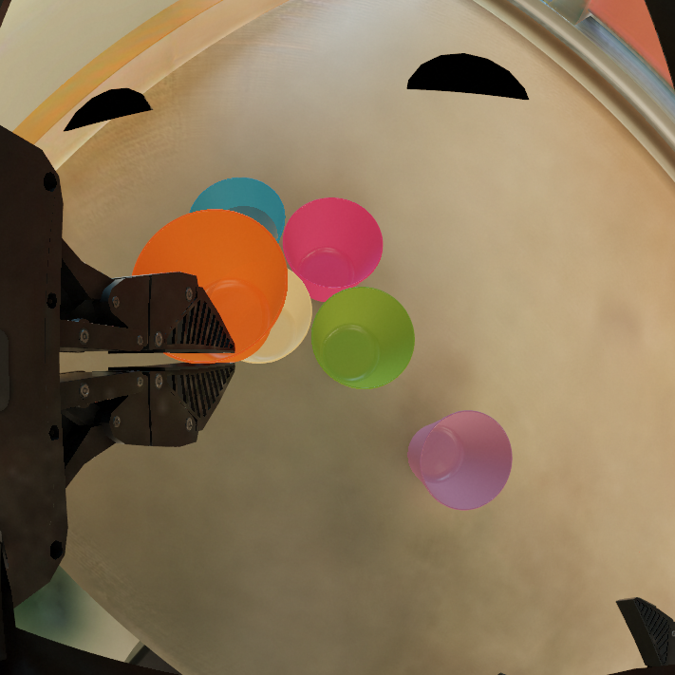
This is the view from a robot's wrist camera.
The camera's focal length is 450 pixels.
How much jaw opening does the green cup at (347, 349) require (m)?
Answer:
0.080 m
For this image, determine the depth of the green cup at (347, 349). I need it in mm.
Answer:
410 mm
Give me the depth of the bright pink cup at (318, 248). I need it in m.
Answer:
0.411 m
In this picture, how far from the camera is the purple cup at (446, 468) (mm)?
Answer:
417 mm
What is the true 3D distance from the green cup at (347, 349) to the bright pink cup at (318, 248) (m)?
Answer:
0.102 m
